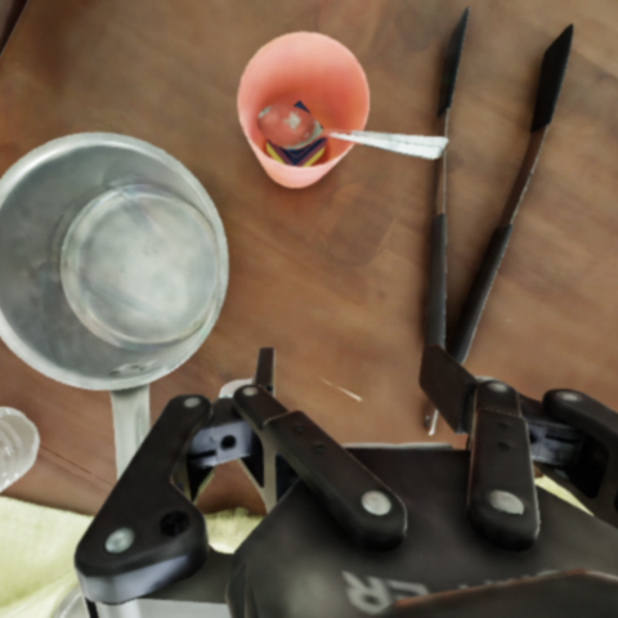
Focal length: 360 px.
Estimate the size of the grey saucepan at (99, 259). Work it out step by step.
Physical size ≈ 15.5 cm
Edge pixels: (18, 160), (183, 361)
Size in the image = √((183 - 18)² + (361 - 160)²) = 260 px
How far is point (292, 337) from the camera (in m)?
0.304
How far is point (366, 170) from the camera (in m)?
0.294
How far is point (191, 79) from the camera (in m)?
0.289
